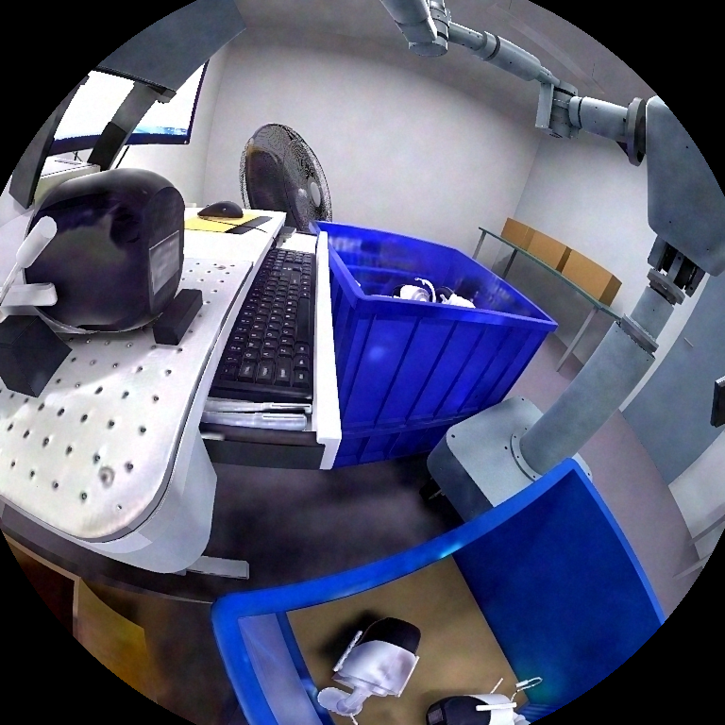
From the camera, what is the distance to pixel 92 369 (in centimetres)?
13.3

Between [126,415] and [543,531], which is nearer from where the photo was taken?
[126,415]

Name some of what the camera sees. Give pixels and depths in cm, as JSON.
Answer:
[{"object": "black fan", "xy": [269, 157], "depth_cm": 79.0}, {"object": "black block", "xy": [52, 356], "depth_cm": 11.1}, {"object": "keyboard tray", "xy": [215, 439], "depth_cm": 18.2}, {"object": "pen", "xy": [309, 410], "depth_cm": 25.8}]

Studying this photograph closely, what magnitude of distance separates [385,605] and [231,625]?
534mm

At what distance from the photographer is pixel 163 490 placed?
0.343 feet

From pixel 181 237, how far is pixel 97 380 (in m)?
0.134

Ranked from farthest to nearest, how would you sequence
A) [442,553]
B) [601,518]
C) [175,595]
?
[175,595] > [601,518] > [442,553]

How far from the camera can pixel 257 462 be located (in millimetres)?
208

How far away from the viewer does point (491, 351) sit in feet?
2.666

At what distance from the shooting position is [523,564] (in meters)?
0.406

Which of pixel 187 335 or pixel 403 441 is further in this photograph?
pixel 403 441

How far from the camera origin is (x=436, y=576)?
55.4 cm

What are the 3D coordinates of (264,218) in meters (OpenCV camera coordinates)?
(-0.230, -0.339, 0.559)

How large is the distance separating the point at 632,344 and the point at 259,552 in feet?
3.858

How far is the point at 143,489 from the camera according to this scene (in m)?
0.095

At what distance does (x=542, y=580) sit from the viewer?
1.157 ft

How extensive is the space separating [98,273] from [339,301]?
23.72 inches

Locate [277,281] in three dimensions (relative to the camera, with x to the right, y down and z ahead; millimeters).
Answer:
(-143, -135, 431)
